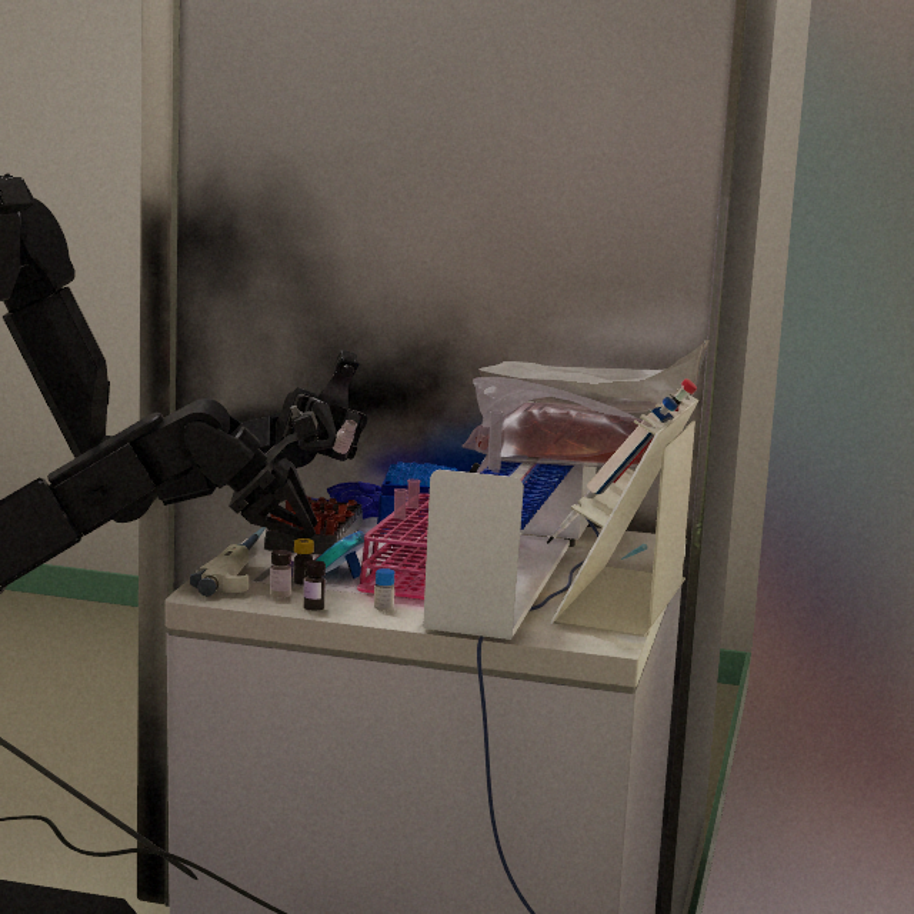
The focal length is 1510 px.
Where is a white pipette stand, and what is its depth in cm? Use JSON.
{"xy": [587, 606], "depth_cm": 174.4}
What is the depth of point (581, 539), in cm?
205.8
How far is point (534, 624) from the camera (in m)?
1.679
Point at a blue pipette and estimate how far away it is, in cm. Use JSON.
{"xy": [637, 444], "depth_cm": 166.5}
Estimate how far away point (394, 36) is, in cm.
212.2
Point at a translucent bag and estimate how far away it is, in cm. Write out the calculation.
Location: (640, 386)
Endpoints: (477, 399), (698, 376)
Apparent size = sqrt((698 - 477)**2 + (399 - 376)**2) = 222 px
True size ~ 27.7 cm
Depth = focal length * true size / apparent size = 1510 * 27.7 / 222 = 188.4 cm
